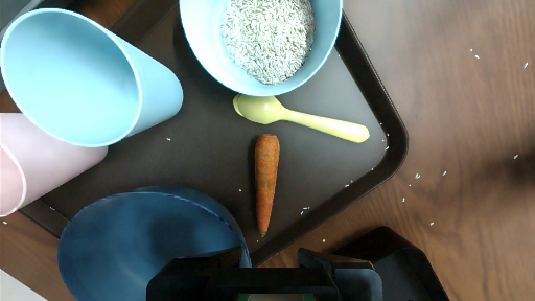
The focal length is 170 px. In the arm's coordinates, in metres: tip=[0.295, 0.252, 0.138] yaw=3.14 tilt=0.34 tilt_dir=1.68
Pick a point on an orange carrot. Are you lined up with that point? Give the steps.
Orange carrot: at (265, 160)
Where the gripper would land: (265, 211)
Error right in the image ≈ 0.001 m
Error up in the image ≈ 0.066 m
Image right, in the arm's axes = (cos(yaw), sin(yaw)) = (cos(3.14), sin(3.14)) = (-1.000, 0.002)
Image up, in the arm's axes = (-sin(yaw), cos(yaw)) = (-0.002, -1.000)
Move = error right × image right + error up × image up = 0.001 × (-1.000, 0.002) + 0.066 × (-0.002, -1.000) = (-0.001, -0.066) m
Goal = tip + move = (0.295, 0.252) + (-0.001, -0.066) = (0.294, 0.186) m
Distance to move = √((-0.001)² + (-0.066)²) = 0.066 m
Lined up (within 0.02 m)? 0.066 ≥ 0.02, so no
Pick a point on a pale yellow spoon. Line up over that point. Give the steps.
Pale yellow spoon: at (266, 115)
Where the gripper would land: (265, 211)
Error right in the image ≈ 0.003 m
Error up in the image ≈ 0.111 m
Image right, in the arm's axes = (cos(yaw), sin(yaw)) = (cos(3.14), sin(3.14)) = (-1.000, 0.002)
Image up, in the arm's axes = (-sin(yaw), cos(yaw)) = (-0.002, -1.000)
Move = error right × image right + error up × image up = 0.003 × (-1.000, 0.002) + 0.111 × (-0.002, -1.000) = (-0.003, -0.111) m
Goal = tip + move = (0.295, 0.252) + (-0.003, -0.111) = (0.292, 0.141) m
Distance to move = √((-0.003)² + (-0.111)²) = 0.111 m
Lined up before moving (within 0.02 m)? 0.111 ≥ 0.02, so no
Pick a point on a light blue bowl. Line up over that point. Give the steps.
Light blue bowl: at (212, 51)
Where the gripper would land: (265, 211)
Error right in the image ≈ -0.048 m
Error up in the image ≈ 0.171 m
Image right, in the arm's axes = (cos(yaw), sin(yaw)) = (cos(3.14), sin(3.14)) = (-1.000, 0.002)
Image up, in the arm's axes = (-sin(yaw), cos(yaw)) = (-0.002, -1.000)
Move = error right × image right + error up × image up = -0.048 × (-1.000, 0.002) + 0.171 × (-0.002, -1.000) = (0.048, -0.171) m
Goal = tip + move = (0.295, 0.252) + (0.048, -0.171) = (0.343, 0.081) m
Distance to move = √(0.048² + (-0.171)²) = 0.178 m
Lined up before moving (within 0.02 m)? 0.178 ≥ 0.02, so no
